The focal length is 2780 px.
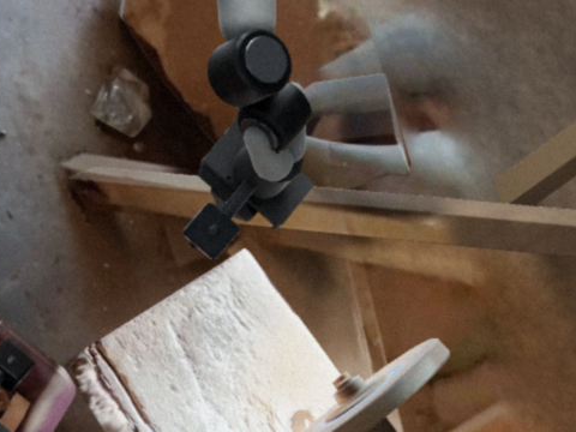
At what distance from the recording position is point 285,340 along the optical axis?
286.1 cm

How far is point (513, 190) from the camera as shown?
3.81 metres

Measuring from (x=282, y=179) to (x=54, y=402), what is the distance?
595 mm

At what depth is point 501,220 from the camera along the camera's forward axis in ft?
10.22

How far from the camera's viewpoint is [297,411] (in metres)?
2.81

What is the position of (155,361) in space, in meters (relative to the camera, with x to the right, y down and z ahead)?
(-0.131, 0.144, 2.753)

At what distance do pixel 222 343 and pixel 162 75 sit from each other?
68.1 centimetres

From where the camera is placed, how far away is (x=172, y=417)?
2.73m

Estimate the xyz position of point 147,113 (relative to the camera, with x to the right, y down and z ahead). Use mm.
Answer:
(-179, -130, 3521)

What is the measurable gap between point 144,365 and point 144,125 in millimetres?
811

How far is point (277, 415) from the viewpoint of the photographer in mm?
2811

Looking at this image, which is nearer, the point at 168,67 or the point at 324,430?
the point at 324,430

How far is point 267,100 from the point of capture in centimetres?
266.0

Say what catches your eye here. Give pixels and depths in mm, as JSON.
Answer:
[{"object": "round grinding wheel", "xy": [378, 391], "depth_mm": 2594}, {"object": "tall wooden stand", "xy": [394, 217], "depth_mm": 3184}, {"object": "small translucent chunk", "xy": [120, 113], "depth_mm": 3486}]

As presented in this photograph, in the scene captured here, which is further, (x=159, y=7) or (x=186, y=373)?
(x=159, y=7)

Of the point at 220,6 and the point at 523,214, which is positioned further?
the point at 523,214

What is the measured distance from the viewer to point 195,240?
271.3 centimetres

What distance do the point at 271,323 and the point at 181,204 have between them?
1.626 feet
